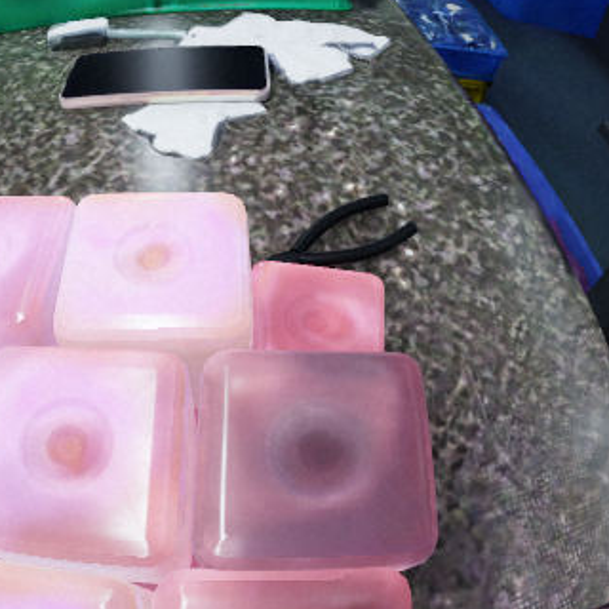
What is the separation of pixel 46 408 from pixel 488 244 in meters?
0.273

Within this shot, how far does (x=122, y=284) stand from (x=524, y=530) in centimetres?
20.6

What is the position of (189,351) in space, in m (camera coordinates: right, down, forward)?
(-0.031, 0.013, 0.139)

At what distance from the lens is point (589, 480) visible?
234 millimetres

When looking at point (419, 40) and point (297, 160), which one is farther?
point (419, 40)

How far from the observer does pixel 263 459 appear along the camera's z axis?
0.116 meters

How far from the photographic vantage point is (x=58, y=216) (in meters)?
0.152

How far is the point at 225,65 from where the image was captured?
1.243 feet

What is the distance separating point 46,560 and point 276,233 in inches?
8.94

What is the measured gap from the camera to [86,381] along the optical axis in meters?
0.121

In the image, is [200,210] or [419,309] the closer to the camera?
[200,210]

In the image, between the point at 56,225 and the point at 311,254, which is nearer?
the point at 56,225

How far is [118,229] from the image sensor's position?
150 millimetres

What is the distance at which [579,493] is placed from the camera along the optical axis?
0.752 ft

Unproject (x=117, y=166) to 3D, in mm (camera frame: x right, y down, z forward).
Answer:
(-120, -92, 320)

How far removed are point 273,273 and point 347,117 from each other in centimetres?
20.7

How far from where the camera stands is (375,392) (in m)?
0.129
